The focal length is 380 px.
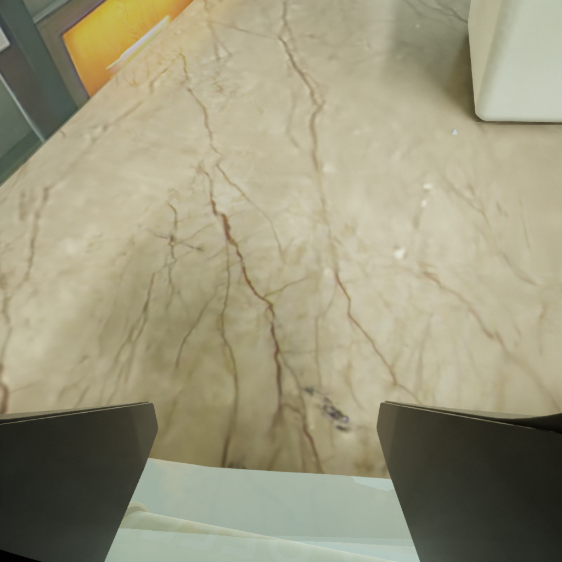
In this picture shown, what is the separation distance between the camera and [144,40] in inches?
18.06

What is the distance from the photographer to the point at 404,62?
0.370 m

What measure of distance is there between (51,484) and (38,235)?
0.971 feet

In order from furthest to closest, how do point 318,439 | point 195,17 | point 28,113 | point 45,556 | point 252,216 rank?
point 195,17 → point 28,113 → point 252,216 → point 318,439 → point 45,556

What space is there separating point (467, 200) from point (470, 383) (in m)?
0.136

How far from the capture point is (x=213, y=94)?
383mm

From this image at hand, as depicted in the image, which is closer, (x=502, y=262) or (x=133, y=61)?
(x=502, y=262)

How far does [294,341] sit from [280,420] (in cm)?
4.7

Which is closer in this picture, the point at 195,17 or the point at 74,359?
the point at 74,359

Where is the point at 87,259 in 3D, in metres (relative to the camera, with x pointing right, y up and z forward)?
(-0.147, 0.016, 0.288)

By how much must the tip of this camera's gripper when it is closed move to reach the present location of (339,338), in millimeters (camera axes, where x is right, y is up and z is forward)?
(40, 7, 110)

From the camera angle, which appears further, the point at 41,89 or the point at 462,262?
the point at 41,89

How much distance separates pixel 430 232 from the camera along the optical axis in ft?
0.857

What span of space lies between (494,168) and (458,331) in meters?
0.141

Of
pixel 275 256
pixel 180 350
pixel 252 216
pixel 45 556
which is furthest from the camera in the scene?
pixel 252 216

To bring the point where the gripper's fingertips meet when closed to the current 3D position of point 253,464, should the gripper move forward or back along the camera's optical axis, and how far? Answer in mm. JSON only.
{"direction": "forward", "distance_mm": 80}

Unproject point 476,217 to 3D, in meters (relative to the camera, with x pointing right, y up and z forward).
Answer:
(0.136, 0.045, 0.263)

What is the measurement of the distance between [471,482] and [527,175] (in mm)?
282

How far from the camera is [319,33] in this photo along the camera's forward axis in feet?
1.375

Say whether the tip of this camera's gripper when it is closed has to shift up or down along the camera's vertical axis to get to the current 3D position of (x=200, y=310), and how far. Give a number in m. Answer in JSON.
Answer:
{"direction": "up", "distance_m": 0.022}

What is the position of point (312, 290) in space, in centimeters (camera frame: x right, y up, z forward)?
(2.0, -0.6, 24.9)

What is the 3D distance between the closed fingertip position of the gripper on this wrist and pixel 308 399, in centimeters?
9.9

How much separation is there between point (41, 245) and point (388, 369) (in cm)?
27.8

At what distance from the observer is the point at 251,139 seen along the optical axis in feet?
1.110

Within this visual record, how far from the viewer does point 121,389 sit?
229 millimetres

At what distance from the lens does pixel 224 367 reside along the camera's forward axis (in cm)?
22.8

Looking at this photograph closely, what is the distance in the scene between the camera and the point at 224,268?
0.877ft
